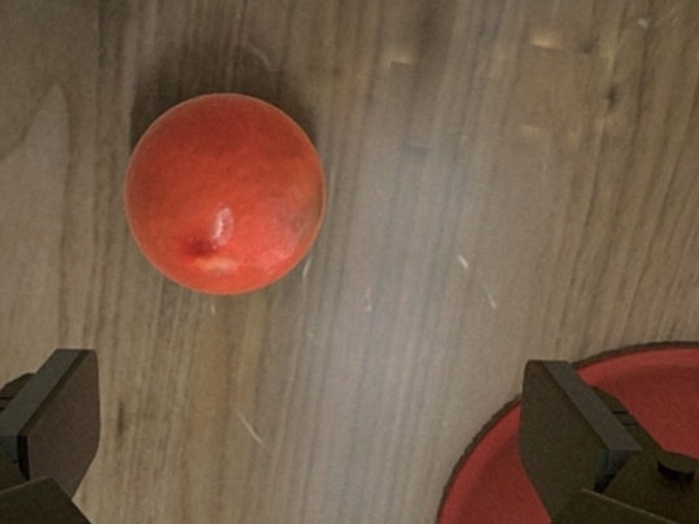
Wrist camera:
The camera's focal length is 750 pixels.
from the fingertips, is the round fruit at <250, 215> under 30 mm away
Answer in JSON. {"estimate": false}
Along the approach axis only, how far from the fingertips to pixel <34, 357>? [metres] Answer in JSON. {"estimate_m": 0.107}
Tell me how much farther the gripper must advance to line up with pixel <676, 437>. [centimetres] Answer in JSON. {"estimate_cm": 8.1}
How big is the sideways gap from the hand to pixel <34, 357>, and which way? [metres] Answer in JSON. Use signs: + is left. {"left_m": 0.097}
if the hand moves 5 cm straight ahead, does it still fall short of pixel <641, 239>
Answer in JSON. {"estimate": true}
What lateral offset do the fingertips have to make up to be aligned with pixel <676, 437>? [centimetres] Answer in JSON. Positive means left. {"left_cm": -11.9}
